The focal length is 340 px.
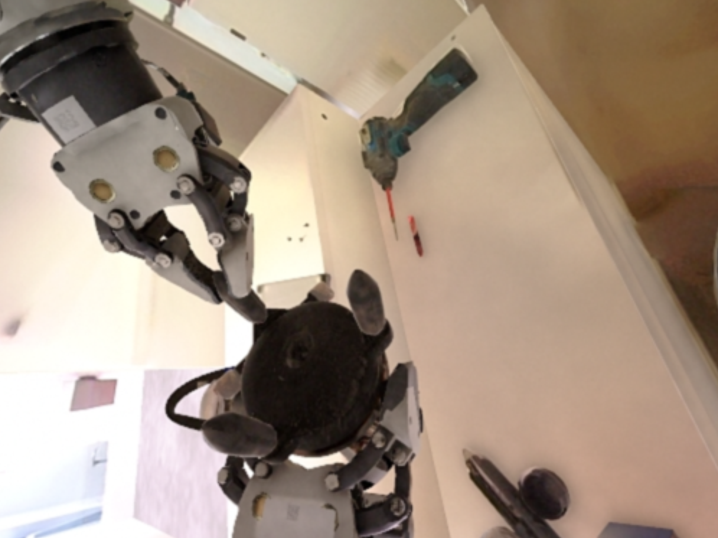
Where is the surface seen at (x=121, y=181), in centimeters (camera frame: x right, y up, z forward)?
(-12.3, 4.5, 16.1)

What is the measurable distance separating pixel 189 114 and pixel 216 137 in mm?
110

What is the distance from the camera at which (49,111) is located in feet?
0.438

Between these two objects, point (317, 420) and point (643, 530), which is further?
point (643, 530)

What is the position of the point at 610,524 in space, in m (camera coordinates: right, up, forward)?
(0.220, -0.227, 0.335)

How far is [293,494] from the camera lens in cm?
18.8

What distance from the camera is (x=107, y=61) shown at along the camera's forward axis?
0.448ft

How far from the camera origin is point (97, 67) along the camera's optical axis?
0.134m

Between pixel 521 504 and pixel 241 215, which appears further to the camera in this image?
pixel 521 504

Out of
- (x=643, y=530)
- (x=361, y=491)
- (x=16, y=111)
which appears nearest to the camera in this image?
(x=16, y=111)

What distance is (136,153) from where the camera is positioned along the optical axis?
15.7 centimetres

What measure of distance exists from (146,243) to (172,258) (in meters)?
0.017

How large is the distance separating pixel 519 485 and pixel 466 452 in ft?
0.196

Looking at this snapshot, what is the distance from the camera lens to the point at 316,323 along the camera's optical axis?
221 millimetres

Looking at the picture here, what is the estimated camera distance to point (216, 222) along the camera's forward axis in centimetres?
17.7

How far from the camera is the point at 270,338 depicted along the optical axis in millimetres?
226

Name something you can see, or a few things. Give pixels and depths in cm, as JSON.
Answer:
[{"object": "teal cordless drill", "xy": [433, 91], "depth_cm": 50.9}, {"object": "black round cap", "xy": [544, 482], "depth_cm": 37.3}]

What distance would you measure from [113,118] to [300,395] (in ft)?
0.552
